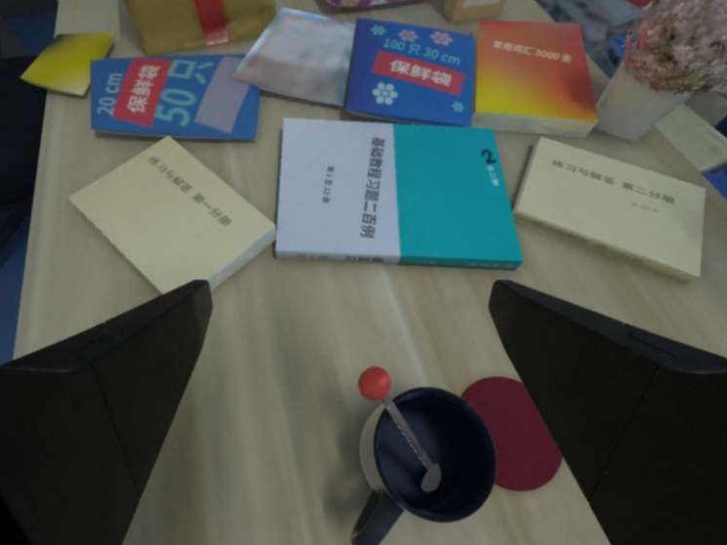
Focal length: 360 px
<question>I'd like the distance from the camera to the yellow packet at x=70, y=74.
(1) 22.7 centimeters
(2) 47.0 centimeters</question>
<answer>2</answer>
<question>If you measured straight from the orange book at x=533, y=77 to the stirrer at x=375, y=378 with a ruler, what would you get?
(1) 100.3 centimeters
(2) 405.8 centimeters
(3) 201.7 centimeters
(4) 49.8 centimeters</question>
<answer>4</answer>
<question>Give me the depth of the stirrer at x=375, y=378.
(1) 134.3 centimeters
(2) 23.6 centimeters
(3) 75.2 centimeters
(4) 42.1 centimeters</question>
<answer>2</answer>
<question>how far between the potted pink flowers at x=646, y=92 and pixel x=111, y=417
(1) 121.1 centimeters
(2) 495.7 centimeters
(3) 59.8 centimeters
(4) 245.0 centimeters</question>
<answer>3</answer>
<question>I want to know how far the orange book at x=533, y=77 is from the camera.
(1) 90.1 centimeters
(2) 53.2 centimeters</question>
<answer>2</answer>
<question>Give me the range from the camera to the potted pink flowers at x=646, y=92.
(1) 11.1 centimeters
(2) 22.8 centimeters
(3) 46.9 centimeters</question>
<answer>3</answer>
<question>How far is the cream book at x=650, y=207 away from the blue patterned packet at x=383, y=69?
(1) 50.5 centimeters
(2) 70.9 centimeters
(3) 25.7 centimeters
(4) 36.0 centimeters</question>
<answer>4</answer>
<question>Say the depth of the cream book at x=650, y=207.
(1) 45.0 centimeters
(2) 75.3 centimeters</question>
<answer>1</answer>
